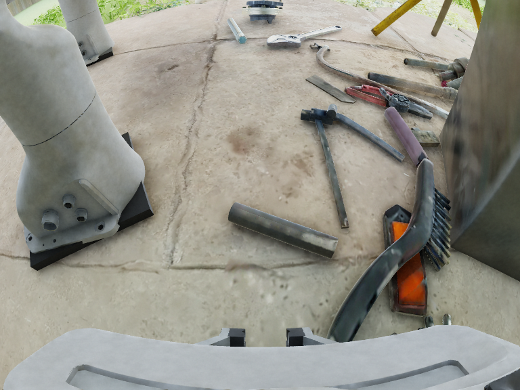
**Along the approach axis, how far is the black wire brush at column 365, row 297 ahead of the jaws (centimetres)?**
8.2 cm or so.

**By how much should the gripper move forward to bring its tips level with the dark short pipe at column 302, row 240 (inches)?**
Still 4.9 in.

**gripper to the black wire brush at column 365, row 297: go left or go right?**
Confirmed: right.

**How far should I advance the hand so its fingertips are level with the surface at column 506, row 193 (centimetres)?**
2.9 cm more.

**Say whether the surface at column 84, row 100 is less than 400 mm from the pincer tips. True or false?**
true

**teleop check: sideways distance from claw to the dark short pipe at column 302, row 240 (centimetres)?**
4.3 cm right, roughly.

